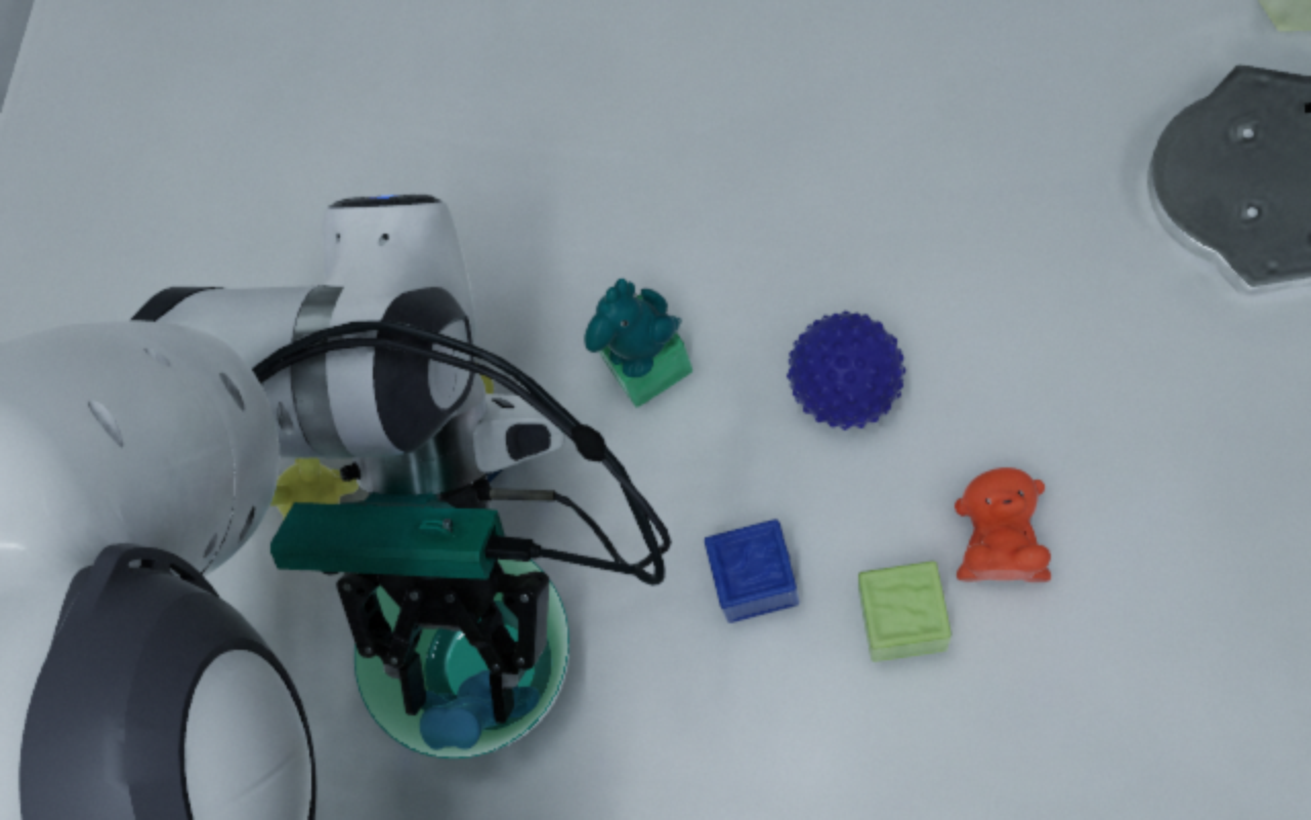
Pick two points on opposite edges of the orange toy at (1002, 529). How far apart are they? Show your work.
Actual size: about 8.0 cm
Endpoints: (1000, 467), (1004, 579)
Apparent size = sqrt((1004 - 1000)^2 + (579 - 467)^2) = 112 px
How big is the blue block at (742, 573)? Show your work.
Actual size: about 5.4 cm
Endpoints: (715, 580), (790, 561)
Apparent size = sqrt((790 - 715)^2 + (580 - 561)^2) = 77 px
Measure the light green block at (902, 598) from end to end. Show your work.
Actual size: about 6.6 cm
Endpoints: (897, 565), (912, 655)
Apparent size = sqrt((912 - 897)^2 + (655 - 565)^2) = 91 px
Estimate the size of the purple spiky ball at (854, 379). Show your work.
Actual size: about 8.6 cm
Endpoints: (805, 330), (888, 413)
Apparent size = sqrt((888 - 805)^2 + (413 - 330)^2) = 117 px
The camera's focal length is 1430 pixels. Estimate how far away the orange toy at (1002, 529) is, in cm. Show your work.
Depth = focal length * actual size / apparent size = 1430 * 8.0 / 112 = 102.1 cm
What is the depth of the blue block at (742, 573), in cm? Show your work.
Depth = focal length * actual size / apparent size = 1430 * 5.4 / 77 = 100.3 cm
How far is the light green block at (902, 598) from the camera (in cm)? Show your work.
Depth = focal length * actual size / apparent size = 1430 * 6.6 / 91 = 103.7 cm
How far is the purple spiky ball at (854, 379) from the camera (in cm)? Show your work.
Depth = focal length * actual size / apparent size = 1430 * 8.6 / 117 = 105.1 cm
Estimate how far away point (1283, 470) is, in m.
1.027
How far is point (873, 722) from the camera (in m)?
1.006
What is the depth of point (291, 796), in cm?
40.6
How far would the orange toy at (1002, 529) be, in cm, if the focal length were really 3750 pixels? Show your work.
Depth = focal length * actual size / apparent size = 3750 * 8.0 / 112 = 267.9 cm
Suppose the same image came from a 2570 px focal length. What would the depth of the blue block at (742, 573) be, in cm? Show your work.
Depth = focal length * actual size / apparent size = 2570 * 5.4 / 77 = 180.2 cm
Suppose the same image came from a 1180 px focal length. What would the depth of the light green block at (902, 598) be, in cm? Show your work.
Depth = focal length * actual size / apparent size = 1180 * 6.6 / 91 = 85.6 cm
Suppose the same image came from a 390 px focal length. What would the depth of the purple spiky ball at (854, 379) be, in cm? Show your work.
Depth = focal length * actual size / apparent size = 390 * 8.6 / 117 = 28.7 cm
